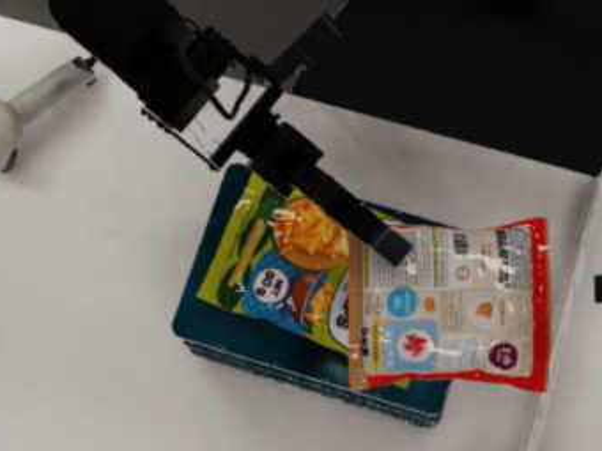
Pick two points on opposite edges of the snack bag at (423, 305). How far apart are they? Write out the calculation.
Physical size: about 19.5 cm
Endpoints: (349, 307), (550, 304)
Apparent size = sqrt((550 - 349)^2 + (307 - 304)^2) = 201 px
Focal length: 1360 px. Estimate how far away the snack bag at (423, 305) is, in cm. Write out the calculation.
Distance from the camera = focal length * physical size / apparent size = 1360 * 19.5 / 201 = 131.9 cm
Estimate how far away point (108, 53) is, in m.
1.181
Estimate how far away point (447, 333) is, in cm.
129.0
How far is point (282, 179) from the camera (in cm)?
123.9
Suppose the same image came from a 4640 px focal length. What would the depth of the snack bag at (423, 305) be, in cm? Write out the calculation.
Distance from the camera = focal length * physical size / apparent size = 4640 * 19.5 / 201 = 450.1 cm
